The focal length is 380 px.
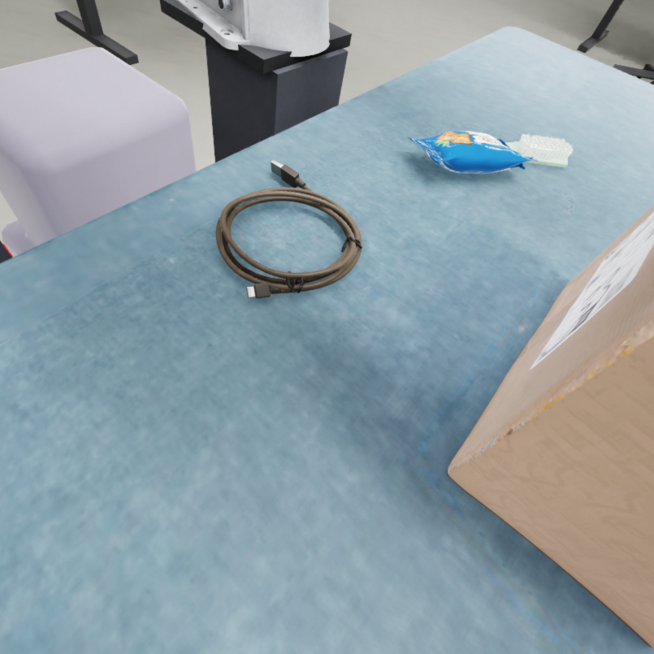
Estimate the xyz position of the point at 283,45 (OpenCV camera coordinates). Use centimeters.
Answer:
(-5.5, -34.7, 49.3)

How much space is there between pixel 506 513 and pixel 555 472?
0.202 ft

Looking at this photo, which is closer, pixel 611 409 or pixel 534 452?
pixel 611 409

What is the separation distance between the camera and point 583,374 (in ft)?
0.43

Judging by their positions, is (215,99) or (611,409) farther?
(215,99)

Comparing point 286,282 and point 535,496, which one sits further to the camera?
point 286,282

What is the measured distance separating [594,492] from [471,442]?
0.221ft

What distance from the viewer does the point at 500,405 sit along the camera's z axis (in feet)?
0.71

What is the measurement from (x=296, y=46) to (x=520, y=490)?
0.55m

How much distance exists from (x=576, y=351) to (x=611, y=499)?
0.189 ft

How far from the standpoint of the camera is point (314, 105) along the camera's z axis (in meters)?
0.58

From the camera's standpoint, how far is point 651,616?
17.5 cm

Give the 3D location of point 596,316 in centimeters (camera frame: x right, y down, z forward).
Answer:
(11.6, -0.4, 17.0)

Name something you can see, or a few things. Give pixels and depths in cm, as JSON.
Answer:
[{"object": "blue snack packet", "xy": [461, 153], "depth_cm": 38.1}]

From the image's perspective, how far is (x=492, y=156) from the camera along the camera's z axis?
39.2 cm

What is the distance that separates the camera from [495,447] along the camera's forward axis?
0.18 m

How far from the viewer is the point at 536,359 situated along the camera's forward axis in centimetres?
22.5

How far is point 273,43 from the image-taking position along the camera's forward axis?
49.0 cm
